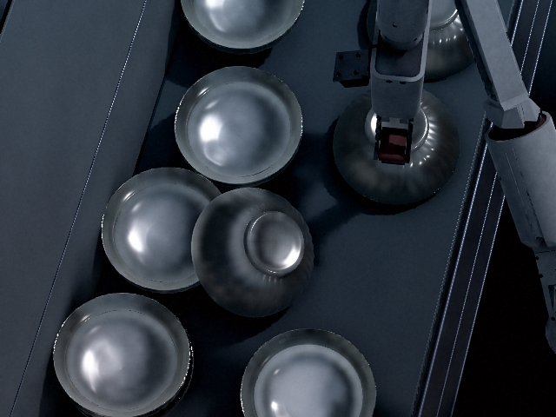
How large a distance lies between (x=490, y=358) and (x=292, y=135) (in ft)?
3.700

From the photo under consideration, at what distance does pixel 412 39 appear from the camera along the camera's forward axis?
1.481 meters

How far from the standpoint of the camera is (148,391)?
5.288 feet

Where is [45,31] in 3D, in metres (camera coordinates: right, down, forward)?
(-0.173, -0.132, 1.403)

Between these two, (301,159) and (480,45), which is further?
(301,159)

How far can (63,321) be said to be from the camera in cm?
161.9

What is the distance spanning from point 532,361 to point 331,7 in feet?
3.569

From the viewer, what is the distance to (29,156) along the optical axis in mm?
1431

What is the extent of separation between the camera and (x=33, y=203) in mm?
1464

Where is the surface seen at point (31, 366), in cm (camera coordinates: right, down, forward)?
(-20.3, 13.0, 155.3)

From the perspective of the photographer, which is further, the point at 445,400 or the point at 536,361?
the point at 536,361

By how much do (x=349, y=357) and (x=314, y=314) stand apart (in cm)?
7.5

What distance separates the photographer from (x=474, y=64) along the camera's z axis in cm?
176.7

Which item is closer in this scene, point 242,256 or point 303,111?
point 242,256

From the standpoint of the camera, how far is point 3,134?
135.9cm

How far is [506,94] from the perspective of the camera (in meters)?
1.424

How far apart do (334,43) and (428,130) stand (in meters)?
0.150
